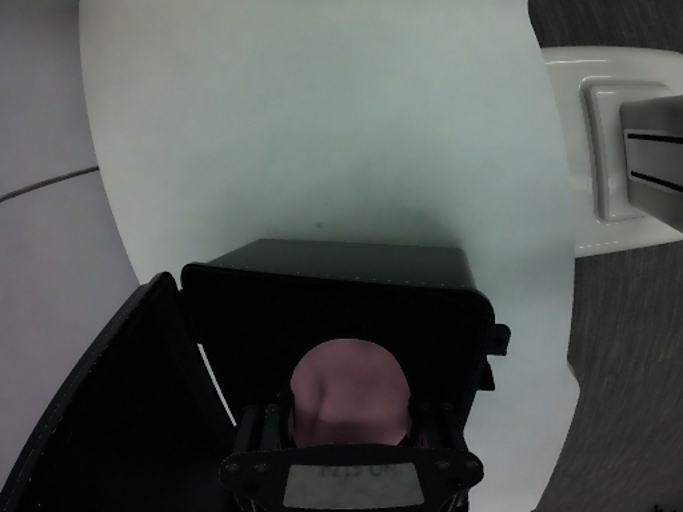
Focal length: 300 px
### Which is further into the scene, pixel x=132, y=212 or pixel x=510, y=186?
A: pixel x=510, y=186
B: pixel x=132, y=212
B

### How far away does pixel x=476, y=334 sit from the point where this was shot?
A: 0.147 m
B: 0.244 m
A

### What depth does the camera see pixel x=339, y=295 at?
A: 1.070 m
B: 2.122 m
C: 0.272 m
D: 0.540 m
C

